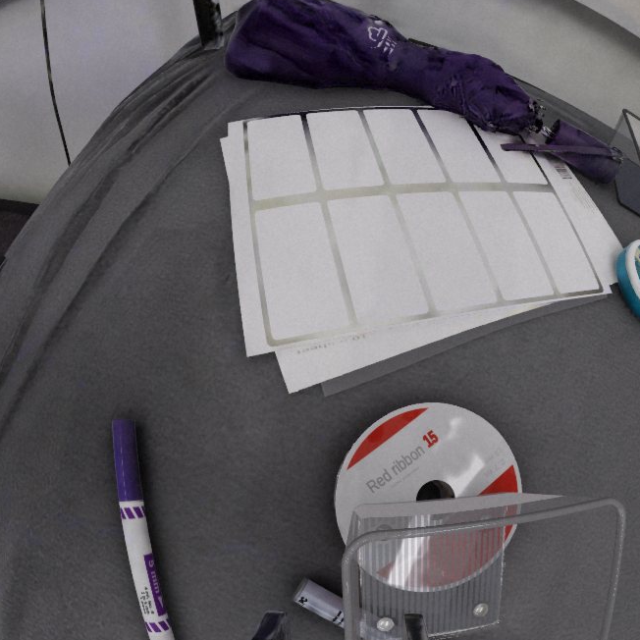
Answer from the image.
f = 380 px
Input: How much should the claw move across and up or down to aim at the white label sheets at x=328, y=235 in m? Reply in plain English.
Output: Move the gripper 0.019m to the left and 0.194m up.
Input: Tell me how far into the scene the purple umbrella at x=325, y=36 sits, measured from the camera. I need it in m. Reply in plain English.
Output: 0.226m or so.
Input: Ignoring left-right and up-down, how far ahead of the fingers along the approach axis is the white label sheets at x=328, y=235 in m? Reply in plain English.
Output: 0.104m or so.
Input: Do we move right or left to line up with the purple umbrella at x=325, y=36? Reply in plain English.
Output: left
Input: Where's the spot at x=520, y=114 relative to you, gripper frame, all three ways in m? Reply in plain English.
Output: Move the gripper 0.140m to the right, 0.333m up and 0.115m forward.
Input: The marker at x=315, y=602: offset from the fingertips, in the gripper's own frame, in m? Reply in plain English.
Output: Using the gripper's own axes, the move from the fingertips to the marker at x=315, y=602 is 0.019m to the left, 0.018m down and 0.058m forward.
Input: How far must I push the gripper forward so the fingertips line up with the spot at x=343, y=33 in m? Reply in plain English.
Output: Roughly 0.085m.
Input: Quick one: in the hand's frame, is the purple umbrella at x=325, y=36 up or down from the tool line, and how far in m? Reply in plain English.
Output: Nudge it 0.383m up.
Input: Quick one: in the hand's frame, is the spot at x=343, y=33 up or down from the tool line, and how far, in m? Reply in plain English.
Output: For the arm to point straight at the spot at x=343, y=33, its up/down shift in the tool frame is 0.400m up.
